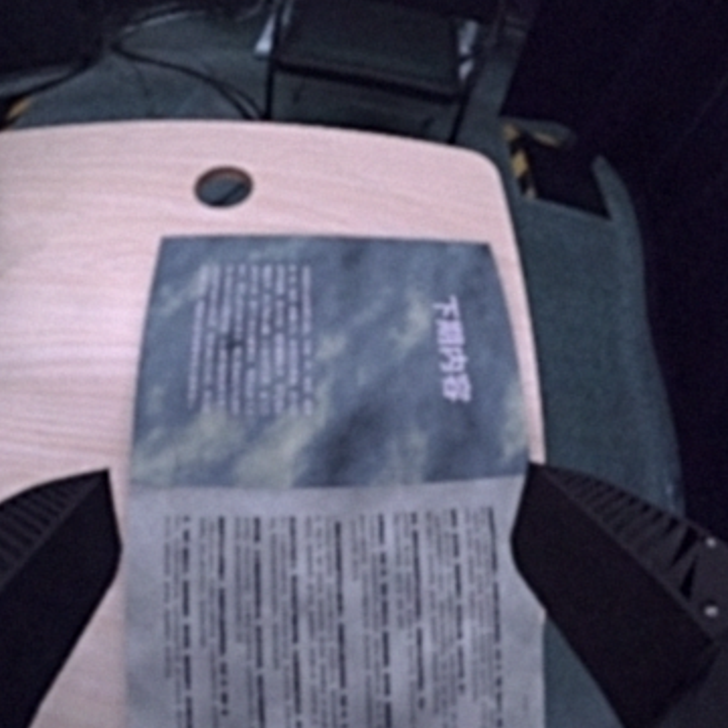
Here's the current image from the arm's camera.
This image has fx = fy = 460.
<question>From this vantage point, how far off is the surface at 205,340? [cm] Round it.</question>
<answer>28 cm</answer>
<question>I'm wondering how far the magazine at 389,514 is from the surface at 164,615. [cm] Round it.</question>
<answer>15 cm</answer>
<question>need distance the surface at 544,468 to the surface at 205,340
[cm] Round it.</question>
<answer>24 cm</answer>
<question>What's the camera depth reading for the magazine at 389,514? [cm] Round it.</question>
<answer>27 cm</answer>
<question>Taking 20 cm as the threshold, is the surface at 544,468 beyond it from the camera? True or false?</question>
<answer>False</answer>
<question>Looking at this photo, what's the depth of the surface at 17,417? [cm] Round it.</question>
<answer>24 cm</answer>
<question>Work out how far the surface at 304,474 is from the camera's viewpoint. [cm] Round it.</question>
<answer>26 cm</answer>
